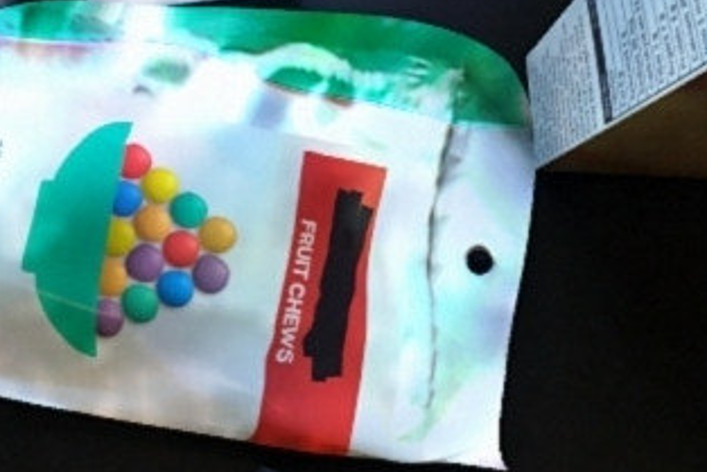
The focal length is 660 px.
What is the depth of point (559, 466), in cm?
21.6
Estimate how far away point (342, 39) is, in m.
0.215
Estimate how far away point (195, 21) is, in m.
0.216
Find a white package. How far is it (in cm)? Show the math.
Pixel: (303, 285)
Edge pixels: (190, 430), (233, 9)
Size in the image = √((233 − 190)² + (430 − 9)²) = 423 px
Physical size ≈ 14.3 cm
Distance = focal length × physical size ÷ size in the image = 660 × 14.3 ÷ 423 = 22.3 cm
